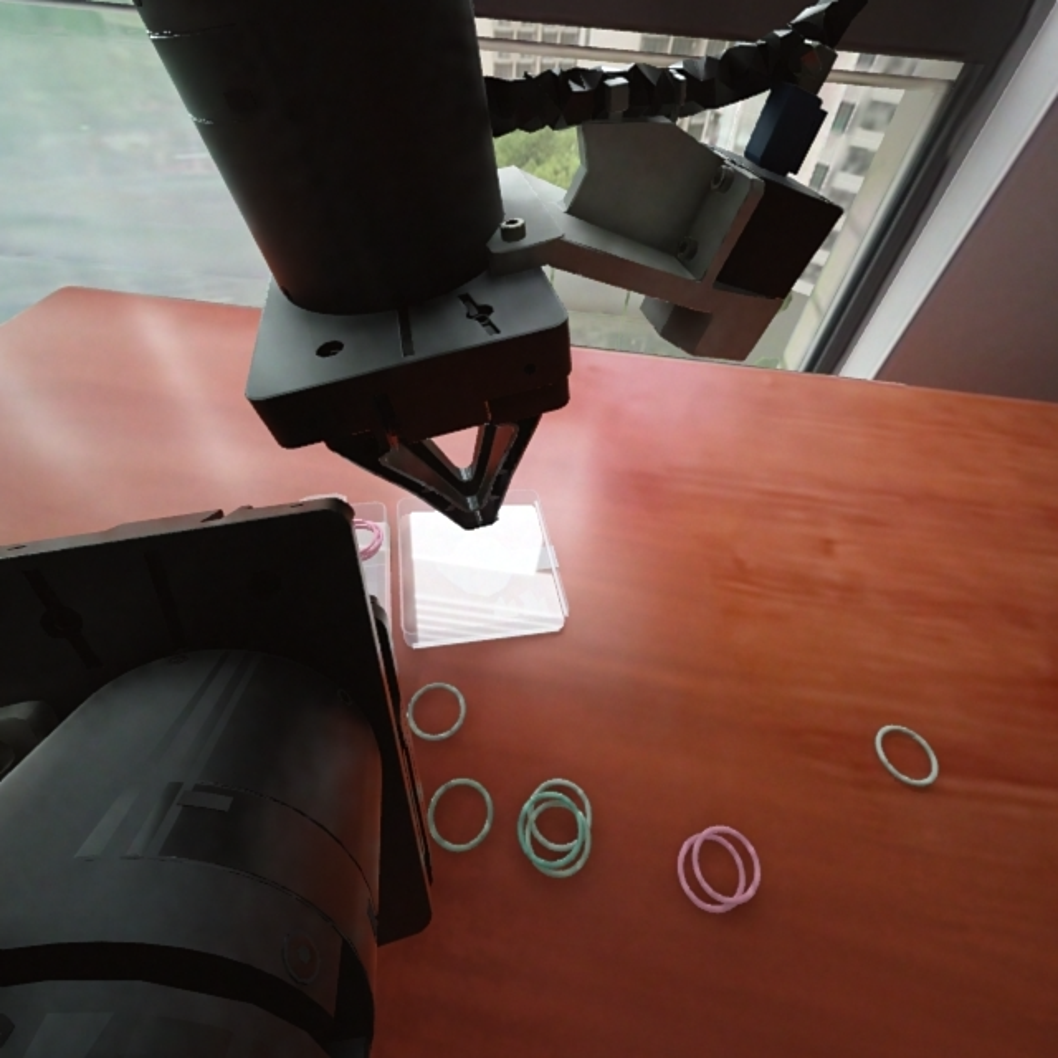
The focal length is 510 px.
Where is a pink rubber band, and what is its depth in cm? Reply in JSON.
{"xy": [733, 832], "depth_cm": 15.9}
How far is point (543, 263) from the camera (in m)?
0.11
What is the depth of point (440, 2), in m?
0.08
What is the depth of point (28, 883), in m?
0.05
